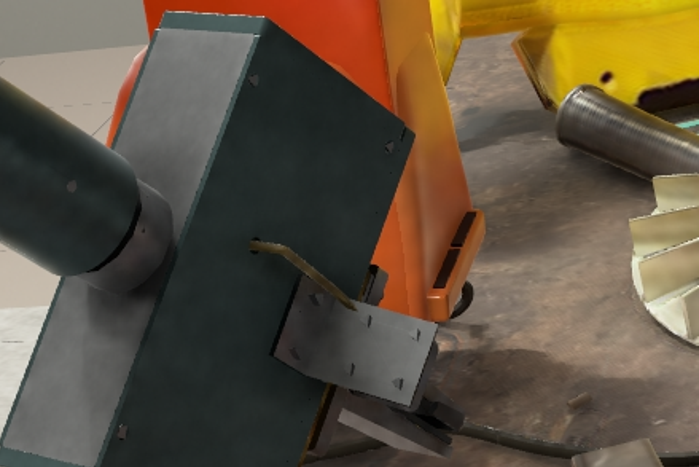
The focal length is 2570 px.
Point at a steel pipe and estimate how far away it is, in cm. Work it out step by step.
Location: (601, 120)
Edge pixels: (617, 167), (640, 110)
Span in pixels = √((640 − 617)² + (167 − 110)²) = 61 px
True span ≈ 3.4 cm
Distance from the camera = focal length × true span ÷ span in pixels = 2570 × 3.4 ÷ 61 = 143.2 cm
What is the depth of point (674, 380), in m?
1.139
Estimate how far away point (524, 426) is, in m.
1.123
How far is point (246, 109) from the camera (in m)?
0.763
